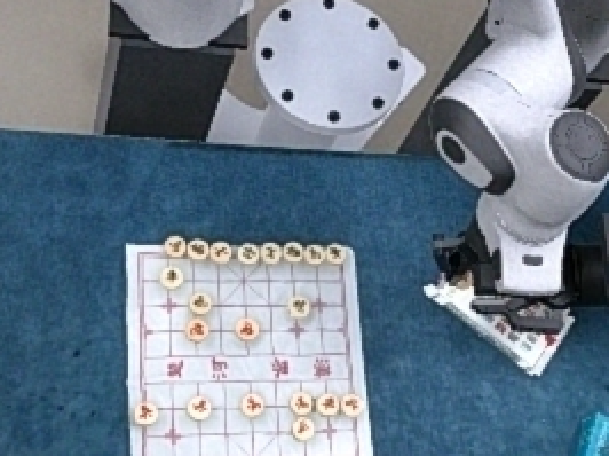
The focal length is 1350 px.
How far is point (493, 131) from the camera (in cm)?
127.1
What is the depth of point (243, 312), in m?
1.55
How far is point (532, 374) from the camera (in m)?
1.62
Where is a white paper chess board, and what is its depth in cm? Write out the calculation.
Pixel: (154, 372)
Edge pixels: (128, 378), (363, 371)
Size in the image = sqrt((363 - 128)^2 + (378 - 371)^2) = 235 px
Real size ≈ 26.5 cm
Depth = focal length * real size / size in the image = 1350 * 26.5 / 235 = 152.2 cm
